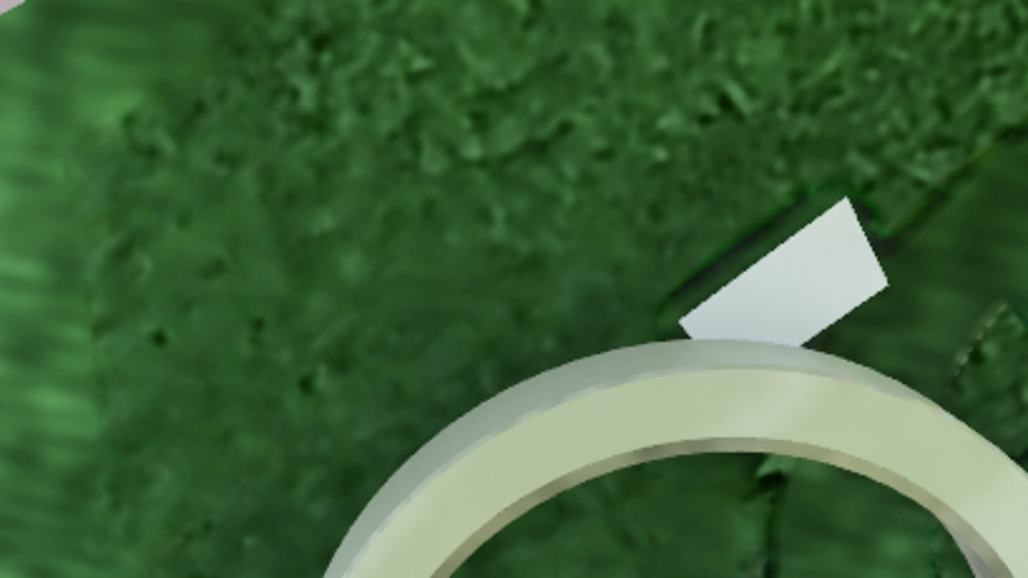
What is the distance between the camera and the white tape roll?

Roughly 142 mm from the viewpoint.

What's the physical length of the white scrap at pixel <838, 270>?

close to 18 mm

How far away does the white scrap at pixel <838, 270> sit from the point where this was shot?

Estimated at 145 mm.

